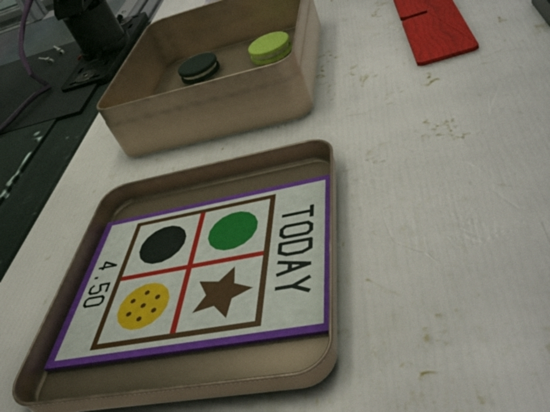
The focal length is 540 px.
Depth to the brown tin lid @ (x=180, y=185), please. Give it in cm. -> 43.3 cm
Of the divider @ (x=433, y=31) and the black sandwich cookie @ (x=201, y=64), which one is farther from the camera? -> the black sandwich cookie
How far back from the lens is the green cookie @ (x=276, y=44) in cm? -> 54.4 cm
